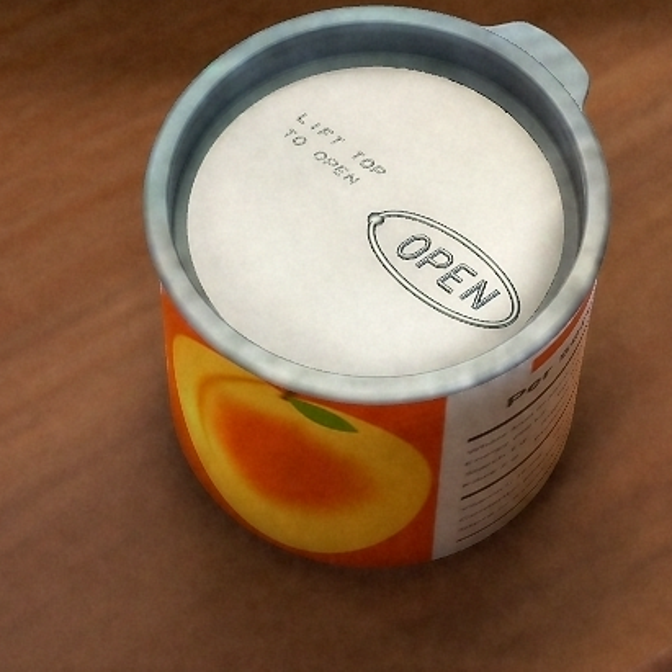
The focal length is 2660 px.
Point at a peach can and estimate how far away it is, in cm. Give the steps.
Location: (362, 254)
Endpoints: (142, 206), (611, 206)
Size in the image = 611 − 142 = 469 px
Real size ≈ 6.6 cm
Depth = focal length × real size / size in the image = 2660 × 6.6 / 469 = 37.4 cm
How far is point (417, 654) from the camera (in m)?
0.398
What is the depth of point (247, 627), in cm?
40.0
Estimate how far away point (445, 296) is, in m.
0.373
